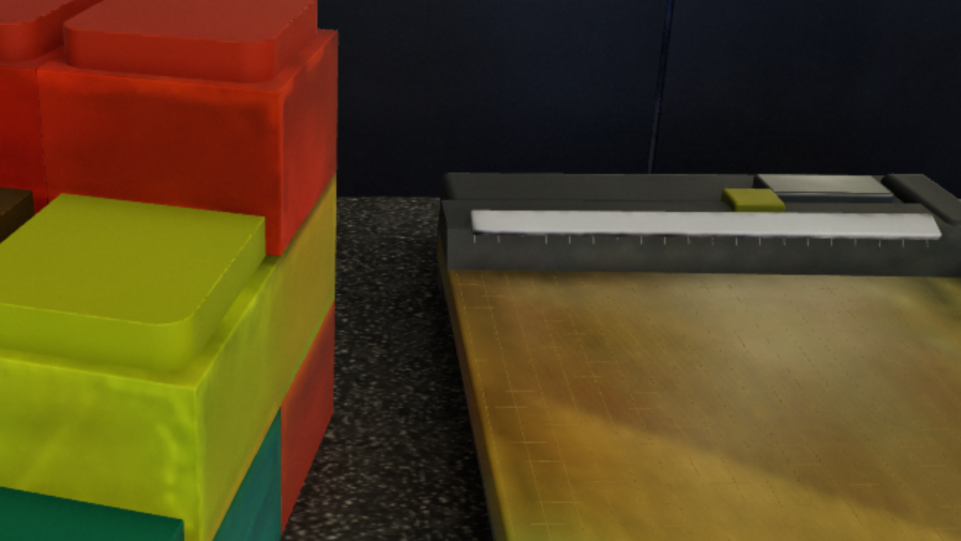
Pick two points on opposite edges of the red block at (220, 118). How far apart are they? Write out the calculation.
Real size ≈ 12.8 cm
Endpoints: (39, 106), (336, 126)
Size in the image = √((336 − 39)² + (126 − 106)²) = 298 px
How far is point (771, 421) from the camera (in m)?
0.48
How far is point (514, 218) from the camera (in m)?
0.61
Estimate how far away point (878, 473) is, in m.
0.45
